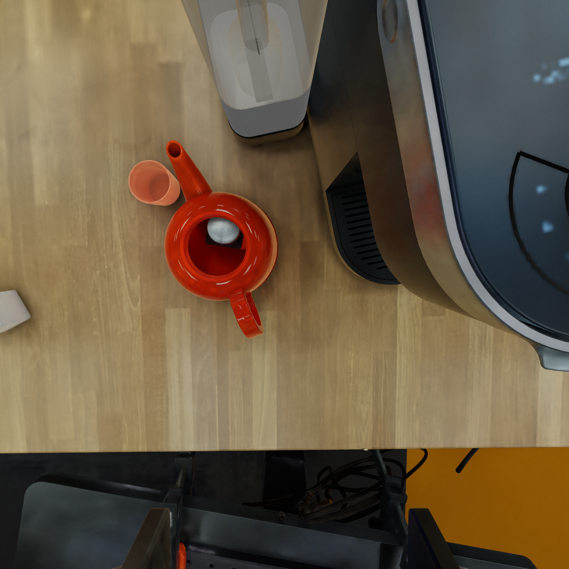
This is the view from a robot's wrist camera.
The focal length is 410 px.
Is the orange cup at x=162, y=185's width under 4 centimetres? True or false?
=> False
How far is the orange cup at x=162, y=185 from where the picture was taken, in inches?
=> 17.1 inches
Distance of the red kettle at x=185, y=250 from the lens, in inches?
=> 14.5 inches
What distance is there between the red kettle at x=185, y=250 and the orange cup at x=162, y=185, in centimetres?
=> 10.9 centimetres
